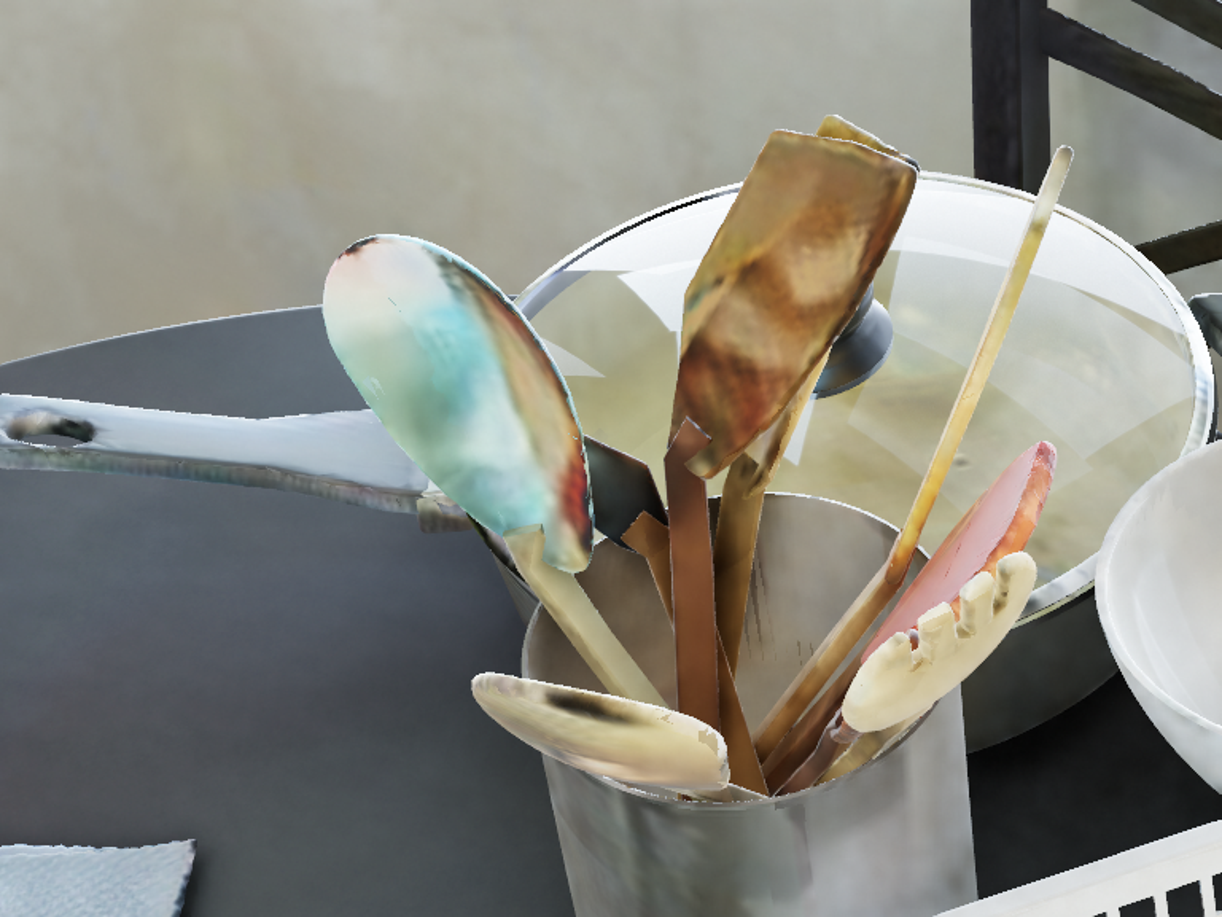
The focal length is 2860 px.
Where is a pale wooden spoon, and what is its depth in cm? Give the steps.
Location: (632, 741)
Edge pixels: (480, 706), (728, 765)
Span in pixels = √((728 − 480)² + (765 − 706)²) = 255 px
Physical span ≈ 6.5 cm
Distance from the camera = focal length × physical span / span in pixels = 2860 × 6.5 / 255 = 72.9 cm
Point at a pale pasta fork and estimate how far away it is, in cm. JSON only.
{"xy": [952, 650], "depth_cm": 70.3}
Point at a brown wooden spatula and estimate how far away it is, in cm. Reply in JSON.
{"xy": [836, 204], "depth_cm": 82.9}
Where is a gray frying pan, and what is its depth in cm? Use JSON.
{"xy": [307, 460], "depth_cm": 105.0}
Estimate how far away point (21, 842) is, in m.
1.03
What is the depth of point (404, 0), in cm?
165.9
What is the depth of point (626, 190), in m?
1.66
